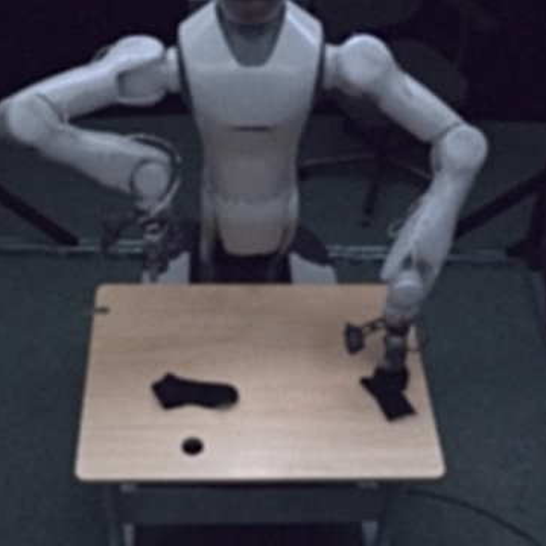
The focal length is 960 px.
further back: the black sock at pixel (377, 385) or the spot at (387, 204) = The spot at (387, 204).
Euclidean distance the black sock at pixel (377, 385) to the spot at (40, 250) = 5.4 ft.
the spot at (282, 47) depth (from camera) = 6.5 ft.
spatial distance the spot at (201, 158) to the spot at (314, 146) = 1.6 ft.
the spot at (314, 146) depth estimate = 13.2 ft.
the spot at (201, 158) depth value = 12.9 ft.
